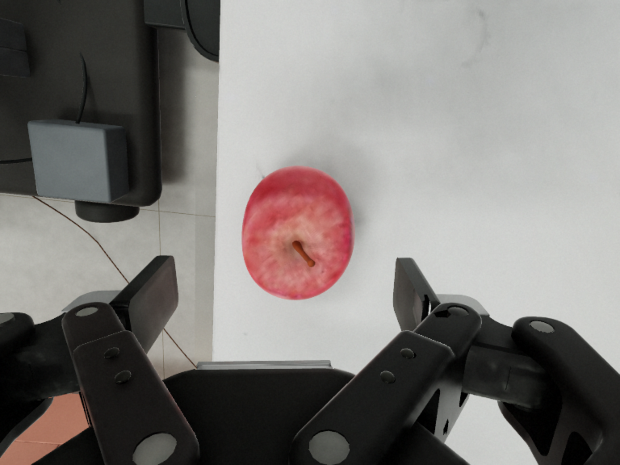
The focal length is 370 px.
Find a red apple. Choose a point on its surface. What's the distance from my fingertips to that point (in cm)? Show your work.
Where the fingertips would meet: at (288, 268), depth ≈ 15.4 cm
Red apple: at (306, 213), depth ≈ 18.6 cm
Forward = object depth − fingertip depth = 18.6 − 15.4 = 3.2 cm
Right of the fingertips ≈ 0.7 cm
Down from the fingertips ≈ -2.5 cm
Distance = √(forward² + right² + down²) = √(3.2² + 0.7² + (-2.5)²) = 4.1 cm
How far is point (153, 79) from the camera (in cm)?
62.4
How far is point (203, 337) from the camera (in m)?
0.922
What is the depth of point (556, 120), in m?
0.233
